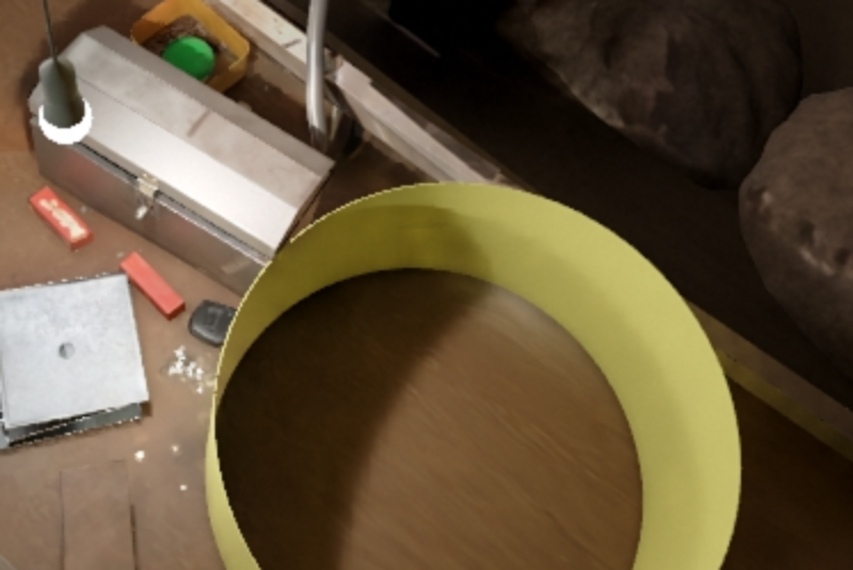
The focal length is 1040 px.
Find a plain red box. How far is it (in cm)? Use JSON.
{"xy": [147, 280], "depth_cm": 176.9}
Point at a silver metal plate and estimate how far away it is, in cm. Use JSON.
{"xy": [35, 399], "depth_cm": 166.8}
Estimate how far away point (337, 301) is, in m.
1.836
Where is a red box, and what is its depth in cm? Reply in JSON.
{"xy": [56, 209], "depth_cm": 179.8}
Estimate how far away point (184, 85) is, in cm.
168.6
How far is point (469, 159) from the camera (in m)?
1.886
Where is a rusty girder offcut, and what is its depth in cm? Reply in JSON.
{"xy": [97, 548], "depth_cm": 151.5}
